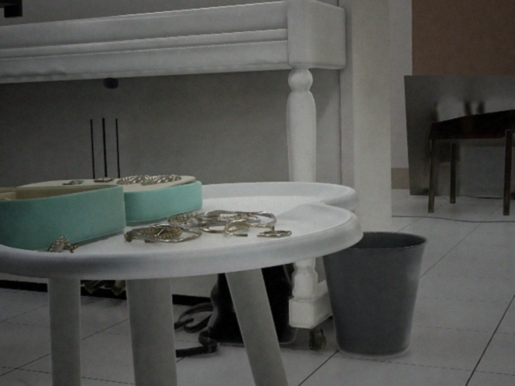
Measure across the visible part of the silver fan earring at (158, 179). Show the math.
Physical size: about 3.1 cm
Edge pixels: (141, 182), (180, 176)
Apparent size = sqrt((180 - 141)^2 + (182 - 176)^2) = 39 px
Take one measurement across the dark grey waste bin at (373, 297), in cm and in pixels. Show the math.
Physical size: about 19.3 cm
Edge pixels: (326, 285), (415, 301)
Apparent size = sqrt((415 - 326)^2 + (301 - 285)^2) = 90 px
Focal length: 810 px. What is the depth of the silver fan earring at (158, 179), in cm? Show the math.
Depth = focal length * physical size / apparent size = 810 * 3.1 / 39 = 64.4 cm
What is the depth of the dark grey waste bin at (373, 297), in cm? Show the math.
Depth = focal length * physical size / apparent size = 810 * 19.3 / 90 = 173.7 cm
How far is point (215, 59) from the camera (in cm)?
182.0
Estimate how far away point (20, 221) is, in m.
0.43
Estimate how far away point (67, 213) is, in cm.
45.4
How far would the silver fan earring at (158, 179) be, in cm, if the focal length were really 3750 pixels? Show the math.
Depth = focal length * physical size / apparent size = 3750 * 3.1 / 39 = 298.1 cm
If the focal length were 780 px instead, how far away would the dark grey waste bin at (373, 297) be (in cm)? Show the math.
Depth = focal length * physical size / apparent size = 780 * 19.3 / 90 = 167.3 cm
